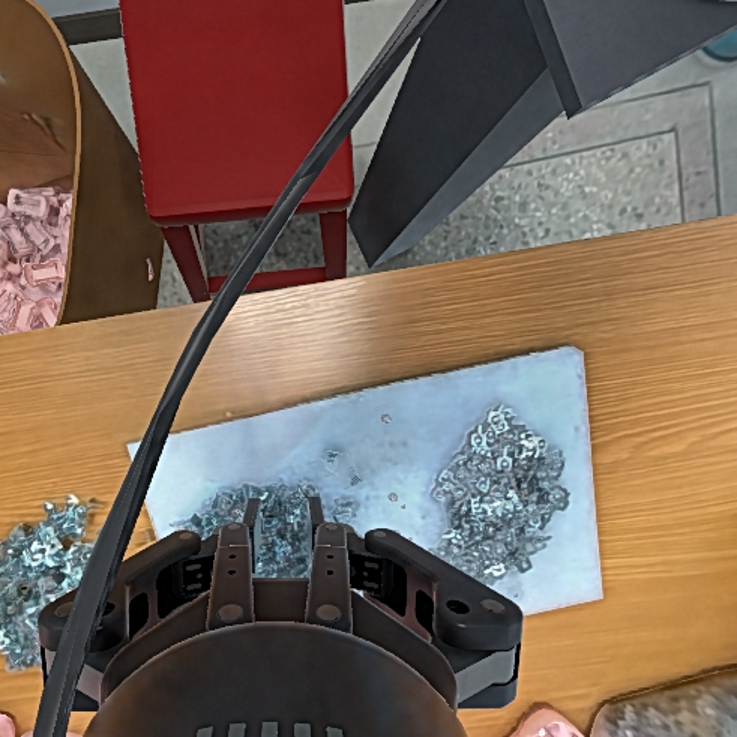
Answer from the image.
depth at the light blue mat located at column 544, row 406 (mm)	281
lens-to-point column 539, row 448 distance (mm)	279
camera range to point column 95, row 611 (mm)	61
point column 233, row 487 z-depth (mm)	233
